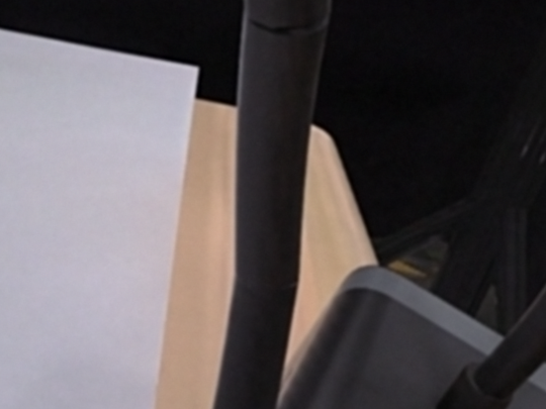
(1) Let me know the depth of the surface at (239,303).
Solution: The distance between the lens and the surface at (239,303) is 7.2 centimetres.
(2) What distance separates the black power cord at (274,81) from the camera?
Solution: Judging by eye, the black power cord at (274,81) is 5.8 centimetres from the camera.
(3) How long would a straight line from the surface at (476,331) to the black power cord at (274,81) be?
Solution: Going straight from the surface at (476,331) to the black power cord at (274,81) covers 11.7 centimetres.
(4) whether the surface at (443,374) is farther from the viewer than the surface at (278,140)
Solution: Yes
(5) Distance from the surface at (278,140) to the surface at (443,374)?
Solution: The Euclidean distance from the surface at (443,374) to the surface at (278,140) measures 9.6 centimetres.
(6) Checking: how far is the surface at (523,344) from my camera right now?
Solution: The z-distance from the camera to the surface at (523,344) is 11.5 centimetres.
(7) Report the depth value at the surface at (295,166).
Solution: The surface at (295,166) lies at roughly 6.5 centimetres from the camera.
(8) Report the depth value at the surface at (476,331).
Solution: The distance between the lens and the surface at (476,331) is 15.8 centimetres.
